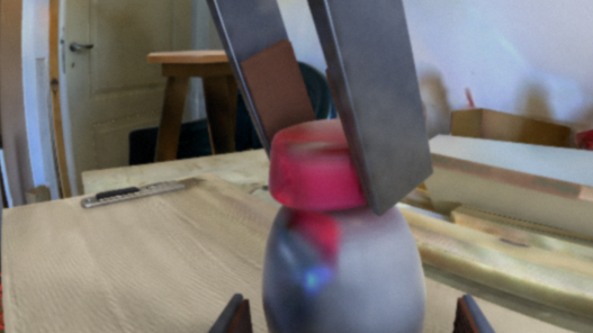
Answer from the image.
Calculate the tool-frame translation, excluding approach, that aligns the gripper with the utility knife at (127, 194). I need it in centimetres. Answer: Shift 24.6 cm left and 1.6 cm down.
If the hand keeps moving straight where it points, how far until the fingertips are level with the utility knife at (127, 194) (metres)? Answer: I'd say 0.233 m.
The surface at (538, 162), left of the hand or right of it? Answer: Should be right.
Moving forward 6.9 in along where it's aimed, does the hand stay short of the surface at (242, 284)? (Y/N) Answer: N
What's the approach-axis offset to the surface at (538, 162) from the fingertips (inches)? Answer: Around 12.0 in forward.
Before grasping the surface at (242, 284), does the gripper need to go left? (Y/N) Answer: Y
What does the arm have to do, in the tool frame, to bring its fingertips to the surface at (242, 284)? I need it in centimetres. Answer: You'd move 7.8 cm left, 3.9 cm down and 10.5 cm forward.
